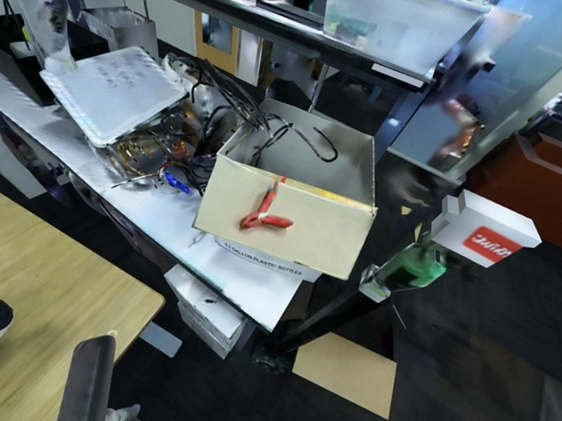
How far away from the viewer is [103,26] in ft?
3.296

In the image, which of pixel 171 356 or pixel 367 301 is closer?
pixel 367 301

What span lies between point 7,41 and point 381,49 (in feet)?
5.285

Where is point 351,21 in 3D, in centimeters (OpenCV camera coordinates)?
(18.7, -51.8, 61.6)

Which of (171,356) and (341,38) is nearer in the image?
(341,38)

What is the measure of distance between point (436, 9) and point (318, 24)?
12.56 inches

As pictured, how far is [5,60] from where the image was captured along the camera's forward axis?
0.753 m

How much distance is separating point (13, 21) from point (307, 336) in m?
1.862

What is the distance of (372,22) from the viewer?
1.952 ft

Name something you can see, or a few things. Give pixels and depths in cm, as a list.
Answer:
- large tub [413, 29]: 56.6 cm

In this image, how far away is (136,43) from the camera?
1099mm

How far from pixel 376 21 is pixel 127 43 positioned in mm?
1187

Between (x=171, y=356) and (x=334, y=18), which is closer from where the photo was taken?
(x=334, y=18)

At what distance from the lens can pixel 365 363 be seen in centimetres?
99.1

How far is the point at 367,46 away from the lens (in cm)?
63.3

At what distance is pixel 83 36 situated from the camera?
102.8cm

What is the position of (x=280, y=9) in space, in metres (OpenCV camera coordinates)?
(-0.010, -0.654, 0.720)

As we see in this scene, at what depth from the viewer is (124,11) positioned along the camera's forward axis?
1.220 metres
